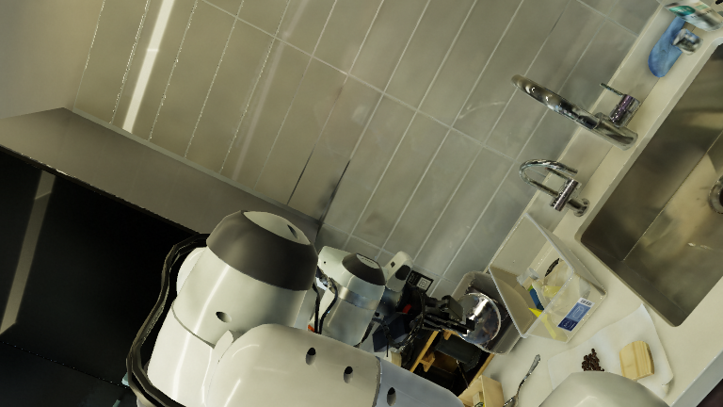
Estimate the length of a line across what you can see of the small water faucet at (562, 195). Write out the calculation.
Physical span: about 9.1 cm
Edge pixels: (556, 210), (571, 178)
Apparent span = sqrt((571 - 556)^2 + (210 - 178)^2) = 35 px
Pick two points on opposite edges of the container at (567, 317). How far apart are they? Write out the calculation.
Physical span: about 22.8 cm
Edge pixels: (512, 318), (569, 249)
Apparent span = sqrt((569 - 512)^2 + (318 - 249)^2) = 89 px
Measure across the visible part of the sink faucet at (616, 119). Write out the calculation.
Physical span: about 12.5 cm
Edge pixels: (611, 143), (622, 93)
Apparent span = sqrt((622 - 611)^2 + (143 - 93)^2) = 51 px
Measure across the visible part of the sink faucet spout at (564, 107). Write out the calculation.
Physical span: about 21.0 cm
Edge pixels: (511, 77), (596, 126)
Apparent span = sqrt((596 - 511)^2 + (126 - 77)^2) = 98 px
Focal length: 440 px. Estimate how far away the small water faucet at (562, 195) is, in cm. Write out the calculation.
Depth = focal length * physical span / apparent span = 440 * 9.1 / 35 = 114.4 cm
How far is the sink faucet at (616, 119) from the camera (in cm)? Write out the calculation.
Depth = focal length * physical span / apparent span = 440 * 12.5 / 51 = 107.8 cm
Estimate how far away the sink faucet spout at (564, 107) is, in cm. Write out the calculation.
Depth = focal length * physical span / apparent span = 440 * 21.0 / 98 = 94.3 cm
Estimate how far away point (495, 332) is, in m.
1.116
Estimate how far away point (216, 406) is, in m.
0.303
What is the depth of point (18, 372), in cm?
104.7
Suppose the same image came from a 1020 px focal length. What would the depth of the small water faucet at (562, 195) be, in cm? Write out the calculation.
Depth = focal length * physical span / apparent span = 1020 * 9.1 / 35 = 265.2 cm
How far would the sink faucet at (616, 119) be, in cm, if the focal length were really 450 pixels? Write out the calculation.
Depth = focal length * physical span / apparent span = 450 * 12.5 / 51 = 110.3 cm
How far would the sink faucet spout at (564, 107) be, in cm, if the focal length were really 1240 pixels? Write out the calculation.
Depth = focal length * physical span / apparent span = 1240 * 21.0 / 98 = 265.7 cm
